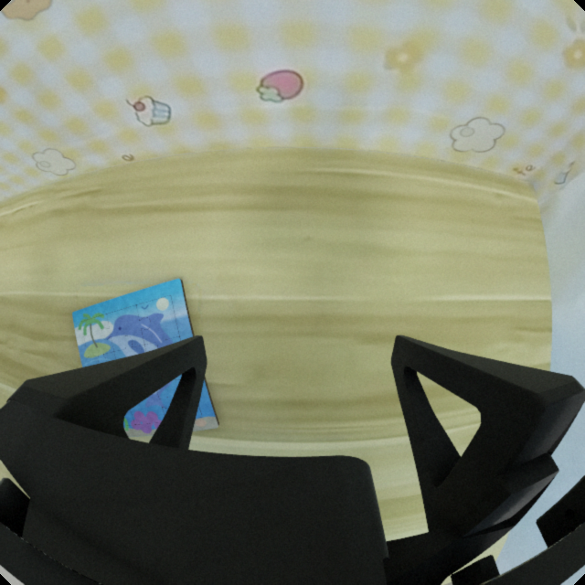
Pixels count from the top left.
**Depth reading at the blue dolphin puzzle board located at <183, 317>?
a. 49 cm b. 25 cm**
b.

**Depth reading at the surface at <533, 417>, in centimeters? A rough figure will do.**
4 cm.

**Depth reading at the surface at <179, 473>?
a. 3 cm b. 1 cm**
a.

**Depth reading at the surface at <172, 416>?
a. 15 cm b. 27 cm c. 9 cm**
c.

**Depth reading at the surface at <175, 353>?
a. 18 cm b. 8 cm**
b.

